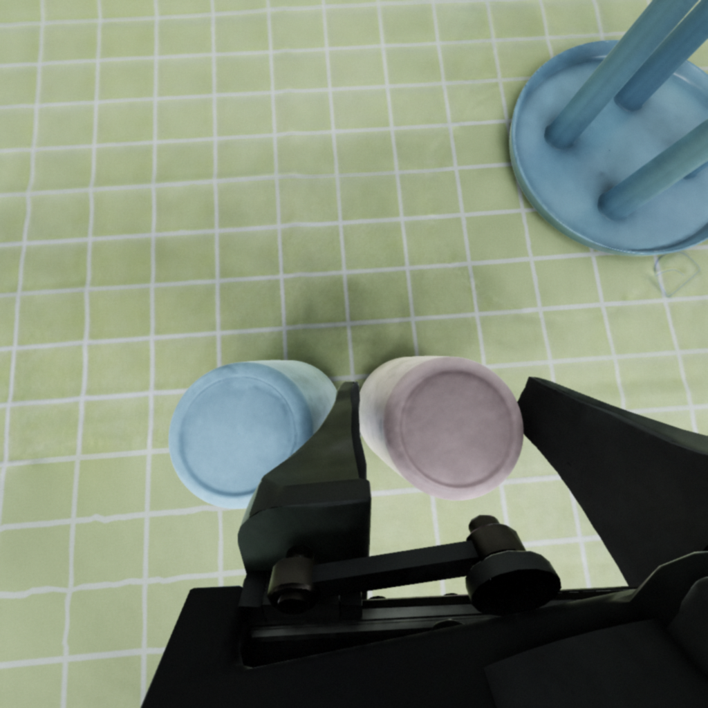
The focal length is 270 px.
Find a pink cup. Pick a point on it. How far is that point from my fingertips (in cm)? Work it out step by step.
Where the fingertips would meet: pixel (444, 396), depth ≈ 11.9 cm
Pink cup: pixel (427, 429), depth ≈ 10.7 cm
Forward = object depth − fingertip depth = 10.7 − 11.9 = -1.2 cm
Right of the fingertips ≈ -1.0 cm
Down from the fingertips ≈ 1.2 cm
Distance = √(forward² + right² + down²) = √((-1.2)² + (-1.0)² + 1.2²) = 2.0 cm
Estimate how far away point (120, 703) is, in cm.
16.4
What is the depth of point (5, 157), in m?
0.211
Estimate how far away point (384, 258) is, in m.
0.203
